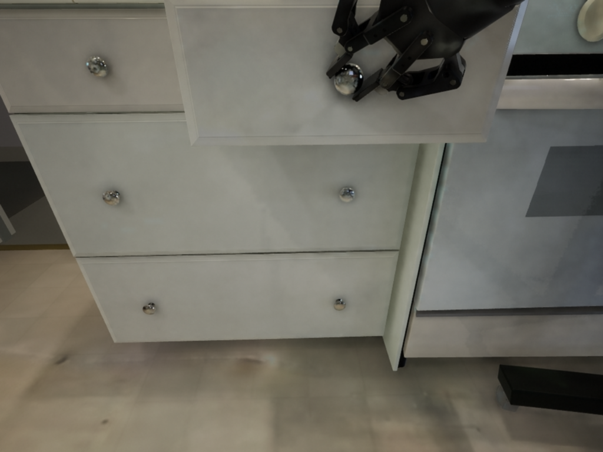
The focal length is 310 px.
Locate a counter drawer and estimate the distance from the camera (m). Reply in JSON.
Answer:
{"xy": [211, 287], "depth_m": 0.759}

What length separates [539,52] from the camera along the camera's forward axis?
1.499 feet

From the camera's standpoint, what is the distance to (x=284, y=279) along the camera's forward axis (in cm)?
75.3

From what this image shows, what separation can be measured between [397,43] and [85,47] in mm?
502

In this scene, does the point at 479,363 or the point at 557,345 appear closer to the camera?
the point at 557,345

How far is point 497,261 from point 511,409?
0.400 m

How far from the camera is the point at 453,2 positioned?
0.205 meters

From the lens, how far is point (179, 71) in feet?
1.120

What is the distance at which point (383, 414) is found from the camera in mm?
789

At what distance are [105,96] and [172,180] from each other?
0.583 feet

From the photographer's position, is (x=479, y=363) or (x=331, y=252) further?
(x=479, y=363)

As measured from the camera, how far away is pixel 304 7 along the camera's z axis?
31.2 centimetres

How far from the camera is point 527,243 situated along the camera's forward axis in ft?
2.069

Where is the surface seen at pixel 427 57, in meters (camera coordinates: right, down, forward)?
(0.110, -0.147, 0.271)

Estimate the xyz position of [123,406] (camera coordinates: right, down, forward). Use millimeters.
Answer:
(-461, 470, 807)

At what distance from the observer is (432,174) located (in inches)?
22.46

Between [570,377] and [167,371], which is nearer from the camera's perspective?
[570,377]

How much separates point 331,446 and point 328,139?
2.337ft
